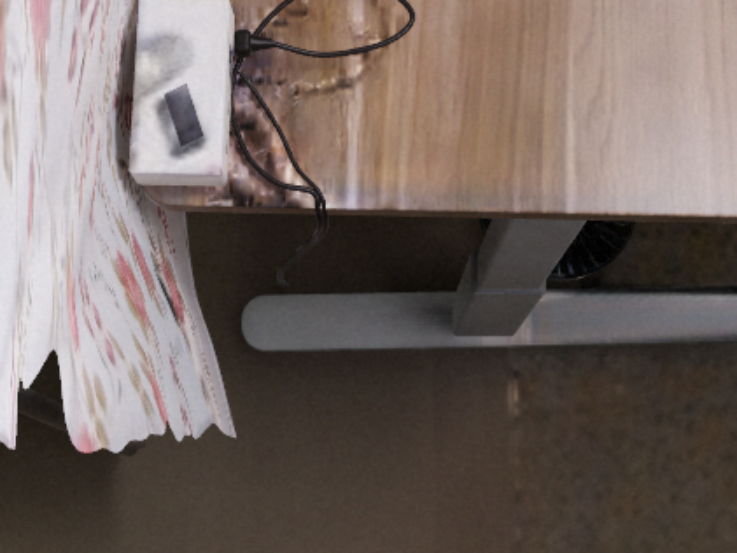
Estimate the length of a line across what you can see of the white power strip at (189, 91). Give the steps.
Real span ~ 7.4 cm
Opposite edges: (133, 89), (230, 93)
Span in pixels = sqrt((230 - 133)**2 + (93 - 89)**2) = 97 px
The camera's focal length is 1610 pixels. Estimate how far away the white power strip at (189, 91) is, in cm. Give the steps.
Distance = focal length * real span / span in pixels = 1610 * 7.4 / 97 = 122.8 cm
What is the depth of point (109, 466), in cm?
207.5
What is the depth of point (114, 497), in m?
2.07
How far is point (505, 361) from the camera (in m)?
2.09
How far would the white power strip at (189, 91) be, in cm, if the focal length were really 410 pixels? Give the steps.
Distance = focal length * real span / span in pixels = 410 * 7.4 / 97 = 31.3 cm
